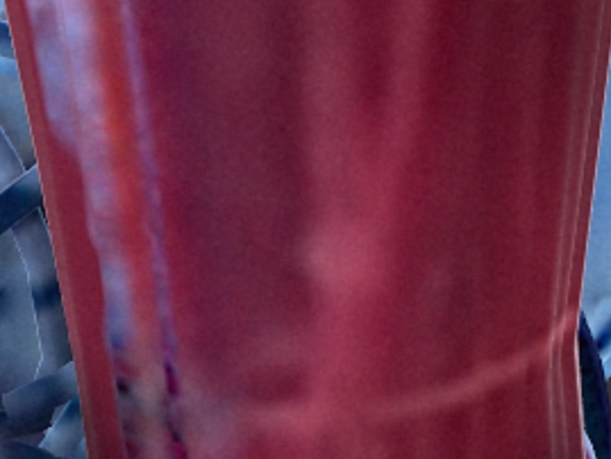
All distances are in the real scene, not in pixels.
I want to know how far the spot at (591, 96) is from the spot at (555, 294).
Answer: about 2.0 cm
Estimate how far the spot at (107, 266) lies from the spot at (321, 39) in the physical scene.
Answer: about 2.8 cm
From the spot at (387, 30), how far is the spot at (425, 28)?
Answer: about 0.3 cm
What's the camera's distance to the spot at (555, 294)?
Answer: about 10.8 cm
